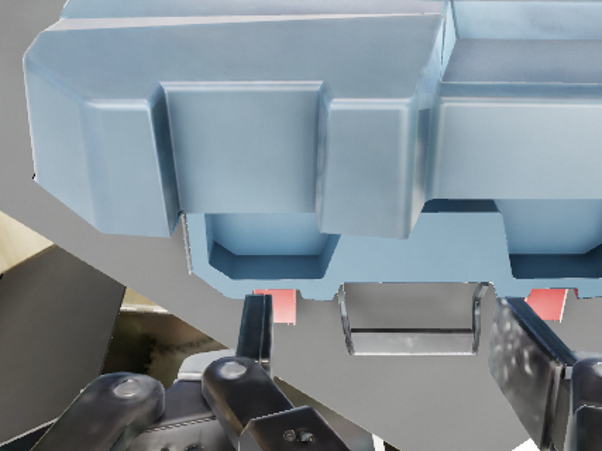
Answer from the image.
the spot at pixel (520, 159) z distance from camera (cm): 19.7
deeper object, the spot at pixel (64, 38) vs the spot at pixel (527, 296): spot at pixel (527, 296)
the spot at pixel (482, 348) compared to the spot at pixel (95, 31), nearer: spot at pixel (95, 31)
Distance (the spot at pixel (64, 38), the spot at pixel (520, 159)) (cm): 14.1
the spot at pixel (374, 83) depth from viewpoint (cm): 17.5
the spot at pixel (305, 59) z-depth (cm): 18.5
